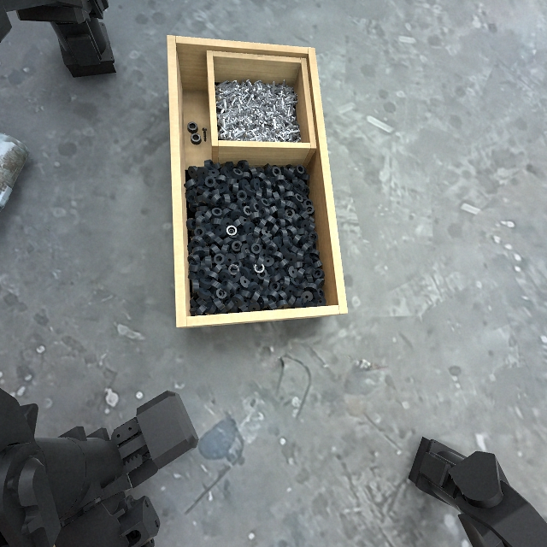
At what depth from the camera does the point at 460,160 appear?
0.543m

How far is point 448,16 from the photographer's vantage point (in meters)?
0.601

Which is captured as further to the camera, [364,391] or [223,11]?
[223,11]

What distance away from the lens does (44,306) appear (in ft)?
1.271

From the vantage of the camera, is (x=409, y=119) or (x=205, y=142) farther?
(x=409, y=119)

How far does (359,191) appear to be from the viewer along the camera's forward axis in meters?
0.496

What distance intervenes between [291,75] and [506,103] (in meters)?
0.438

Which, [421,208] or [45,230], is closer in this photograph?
[45,230]

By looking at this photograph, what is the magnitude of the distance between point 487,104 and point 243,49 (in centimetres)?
46.9

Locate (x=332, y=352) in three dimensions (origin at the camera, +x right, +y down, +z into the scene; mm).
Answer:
(83, 112, 441)

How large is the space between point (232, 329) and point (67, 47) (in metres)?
0.436

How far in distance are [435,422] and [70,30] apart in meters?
0.710

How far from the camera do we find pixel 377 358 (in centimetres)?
45.1

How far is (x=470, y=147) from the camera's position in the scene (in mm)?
552

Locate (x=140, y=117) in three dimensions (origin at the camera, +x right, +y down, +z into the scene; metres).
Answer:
(-0.194, -0.227, 0.454)

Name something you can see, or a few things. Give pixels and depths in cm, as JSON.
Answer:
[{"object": "light wooden parts box", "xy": [181, 62], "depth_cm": 41.9}]

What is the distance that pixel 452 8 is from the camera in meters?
0.606

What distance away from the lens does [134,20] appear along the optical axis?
48.1 cm
